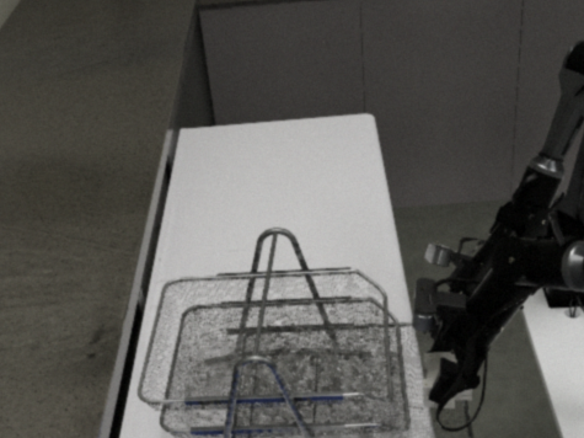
farther object (point (475, 138) | point (498, 299)): point (475, 138)
point (339, 83) observed depth (meters): 2.92
point (453, 142) z distance from camera (meters): 3.04
3D dist point (354, 58) to point (475, 138) (meters): 0.51
nearer item, point (65, 174) vs point (354, 58): point (65, 174)
point (498, 299) to point (65, 174) dist (meters): 1.06
estimated depth of point (351, 83) (meters): 2.92
